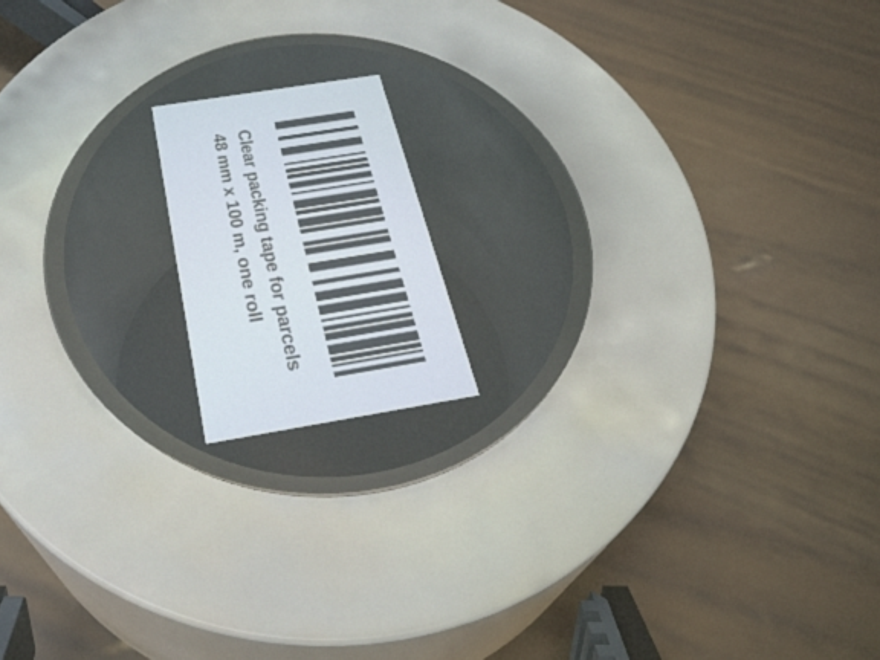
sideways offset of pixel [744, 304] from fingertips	Right by 9 cm
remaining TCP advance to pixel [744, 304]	7 cm
